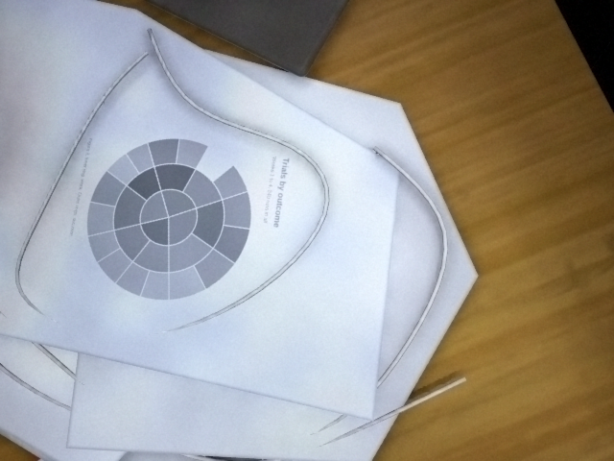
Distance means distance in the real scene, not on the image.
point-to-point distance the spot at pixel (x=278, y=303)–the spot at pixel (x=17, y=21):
276 mm
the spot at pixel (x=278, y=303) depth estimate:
499 mm
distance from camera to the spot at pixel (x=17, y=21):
561 mm
